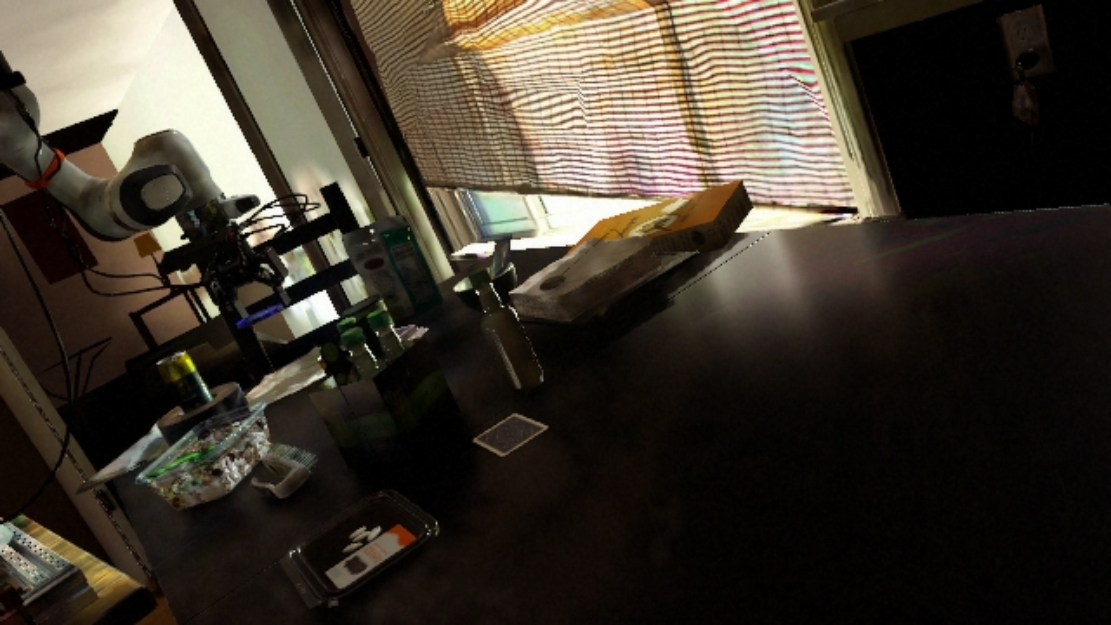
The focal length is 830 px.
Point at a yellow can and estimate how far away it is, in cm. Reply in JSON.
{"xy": [179, 377], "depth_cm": 147.3}
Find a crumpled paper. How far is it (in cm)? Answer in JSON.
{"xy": [294, 384], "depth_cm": 153.5}
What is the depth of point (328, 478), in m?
1.050
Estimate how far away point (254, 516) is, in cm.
103.0
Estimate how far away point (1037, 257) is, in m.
0.837
